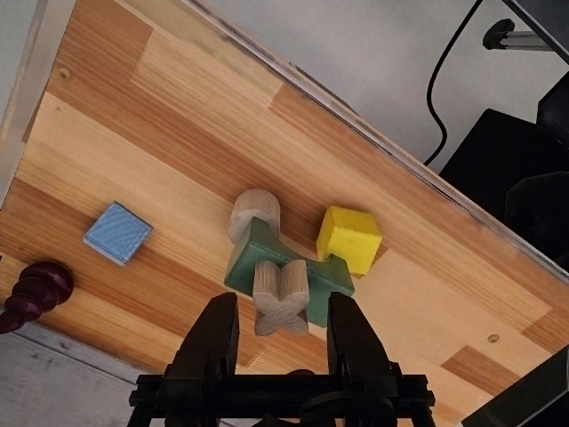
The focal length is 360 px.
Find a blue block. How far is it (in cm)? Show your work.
Position in the image: (117, 226)
Edges: (102, 253), (133, 213)
Size in the image = √((133 - 102)² + (253 - 213)²) = 51 px
Real size ≈ 3.1 cm
Distance = focal length · real size / size in the image = 360 · 3.1 / 51 = 21.9 cm
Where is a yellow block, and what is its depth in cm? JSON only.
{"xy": [358, 235], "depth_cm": 20.0}
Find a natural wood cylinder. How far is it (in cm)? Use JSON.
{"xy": [248, 205], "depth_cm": 19.7}
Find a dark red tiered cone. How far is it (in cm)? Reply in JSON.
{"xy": [51, 284], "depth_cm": 23.1}
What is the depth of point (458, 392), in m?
0.300
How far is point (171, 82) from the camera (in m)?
0.193
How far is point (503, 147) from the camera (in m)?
0.629
